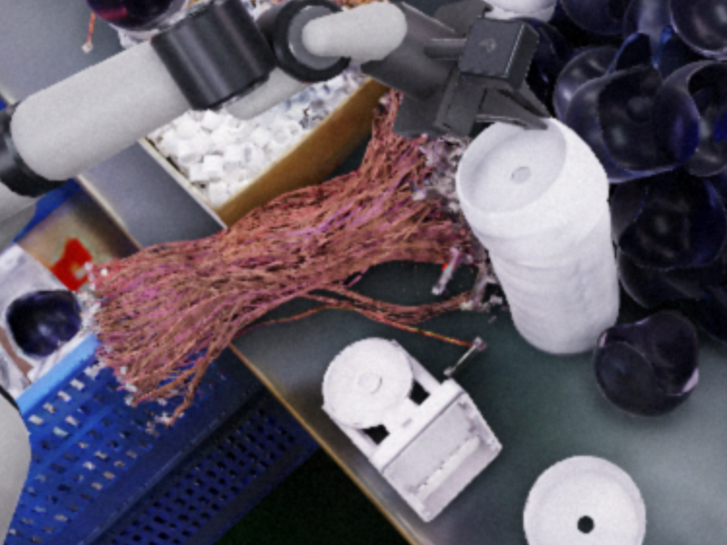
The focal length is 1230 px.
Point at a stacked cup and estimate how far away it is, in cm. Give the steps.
Location: (551, 192)
Endpoints: (465, 219), (593, 155)
Size in pixels = sqrt((593 - 465)^2 + (219 - 155)^2) = 143 px
Physical size: about 10.5 cm
Distance from the camera = focal length * physical size / size in pixels = 1230 * 10.5 / 143 = 90.3 cm
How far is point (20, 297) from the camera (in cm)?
165.0
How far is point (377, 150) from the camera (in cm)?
128.5
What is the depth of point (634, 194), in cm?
107.0
